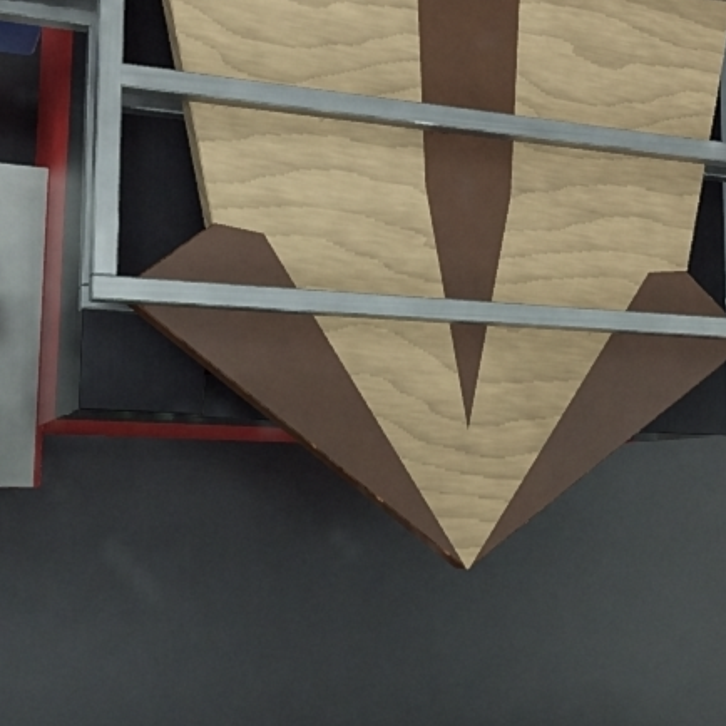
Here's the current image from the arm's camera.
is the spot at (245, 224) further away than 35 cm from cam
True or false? False
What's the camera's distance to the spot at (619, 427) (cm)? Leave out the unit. 23.0
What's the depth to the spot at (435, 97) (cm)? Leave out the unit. 22.2
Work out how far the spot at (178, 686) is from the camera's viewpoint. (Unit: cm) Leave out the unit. 29.2
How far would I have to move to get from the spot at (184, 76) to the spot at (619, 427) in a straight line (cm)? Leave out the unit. 10.5
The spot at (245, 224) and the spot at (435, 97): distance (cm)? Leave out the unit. 4.6
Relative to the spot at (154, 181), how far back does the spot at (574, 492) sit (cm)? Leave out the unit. 13.0
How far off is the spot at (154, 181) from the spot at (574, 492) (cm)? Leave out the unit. 17.7
